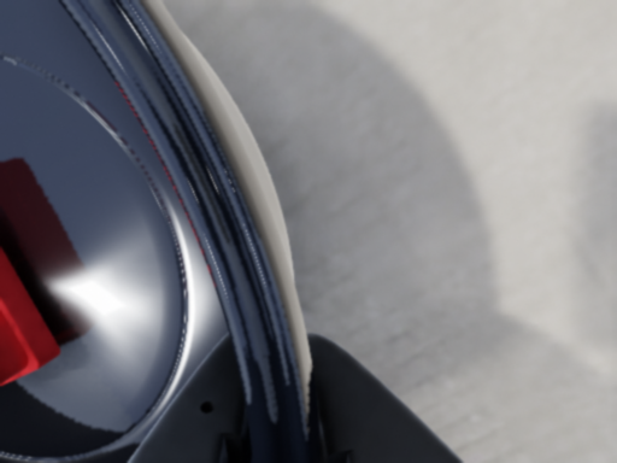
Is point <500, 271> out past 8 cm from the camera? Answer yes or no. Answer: Yes.
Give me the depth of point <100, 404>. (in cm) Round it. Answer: 10
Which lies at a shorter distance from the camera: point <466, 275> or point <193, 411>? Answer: point <193, 411>
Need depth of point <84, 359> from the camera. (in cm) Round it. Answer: 10
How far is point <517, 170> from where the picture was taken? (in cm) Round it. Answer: 10
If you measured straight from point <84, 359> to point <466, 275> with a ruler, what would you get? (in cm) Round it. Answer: 8
